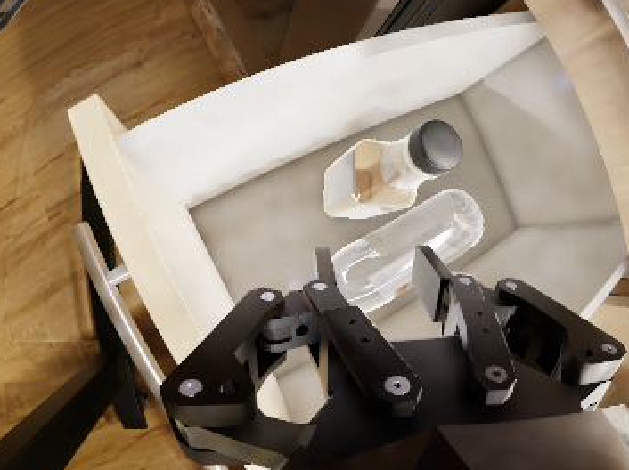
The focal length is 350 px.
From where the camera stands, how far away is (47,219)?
704mm

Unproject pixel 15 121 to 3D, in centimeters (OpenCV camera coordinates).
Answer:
(-82.9, -32.5, 68.0)

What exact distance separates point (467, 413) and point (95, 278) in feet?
0.614

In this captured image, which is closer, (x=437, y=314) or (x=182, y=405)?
(x=182, y=405)

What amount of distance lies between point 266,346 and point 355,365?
1.91 inches

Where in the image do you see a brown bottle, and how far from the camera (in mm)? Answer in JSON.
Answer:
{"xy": [378, 175], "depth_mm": 289}

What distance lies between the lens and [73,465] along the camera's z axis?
675 millimetres

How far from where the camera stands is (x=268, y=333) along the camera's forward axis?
0.118 meters

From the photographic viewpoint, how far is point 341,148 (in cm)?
44.0

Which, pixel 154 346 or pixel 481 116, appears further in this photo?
pixel 154 346

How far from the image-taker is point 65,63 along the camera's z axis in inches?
28.27

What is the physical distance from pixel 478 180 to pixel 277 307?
47.2 centimetres

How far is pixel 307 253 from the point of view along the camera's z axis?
1.392 ft

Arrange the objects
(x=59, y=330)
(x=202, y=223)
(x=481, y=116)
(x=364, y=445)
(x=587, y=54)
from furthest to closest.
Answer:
(x=59, y=330), (x=481, y=116), (x=202, y=223), (x=587, y=54), (x=364, y=445)

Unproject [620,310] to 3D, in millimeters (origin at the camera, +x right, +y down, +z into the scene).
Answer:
(301, 71, 242)

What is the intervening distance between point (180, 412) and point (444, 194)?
1.322 ft

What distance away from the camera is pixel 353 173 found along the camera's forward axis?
1.043ft

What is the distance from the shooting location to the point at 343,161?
1.151 feet
